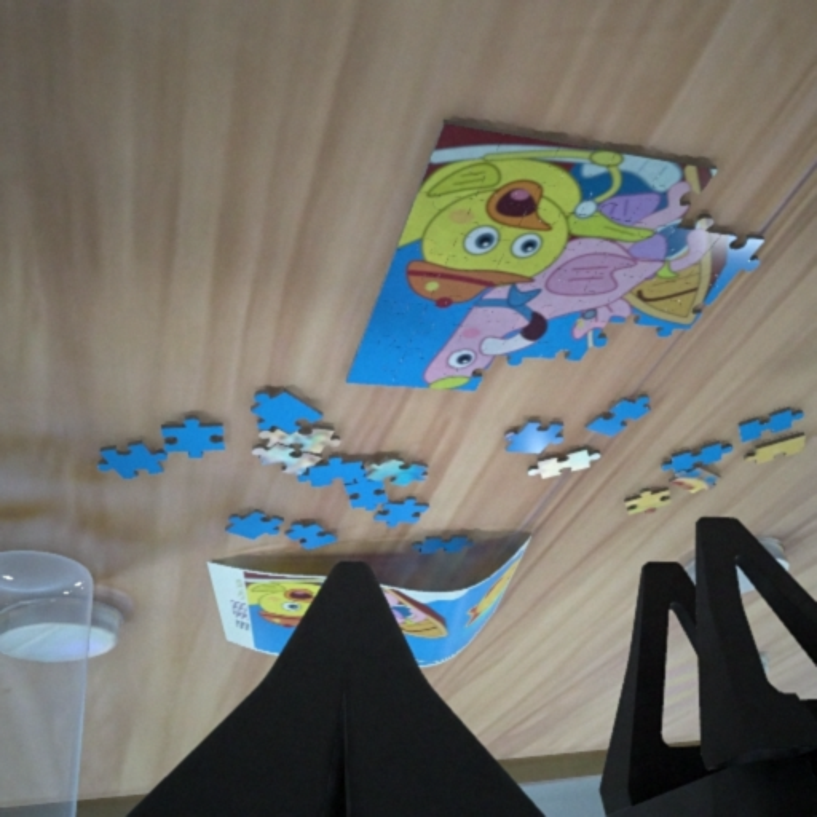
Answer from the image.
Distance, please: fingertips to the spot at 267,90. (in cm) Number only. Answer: 11.7
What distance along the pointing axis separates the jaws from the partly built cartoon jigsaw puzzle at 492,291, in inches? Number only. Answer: 5.4
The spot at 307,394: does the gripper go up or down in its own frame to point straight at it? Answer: down
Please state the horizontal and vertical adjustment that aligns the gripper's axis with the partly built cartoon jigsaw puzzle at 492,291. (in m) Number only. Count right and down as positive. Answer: 0.037, 0.012
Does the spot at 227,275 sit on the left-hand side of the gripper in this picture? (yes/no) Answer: yes
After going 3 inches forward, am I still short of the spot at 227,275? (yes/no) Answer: yes
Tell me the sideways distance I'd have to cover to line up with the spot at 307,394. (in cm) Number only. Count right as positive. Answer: -2.1
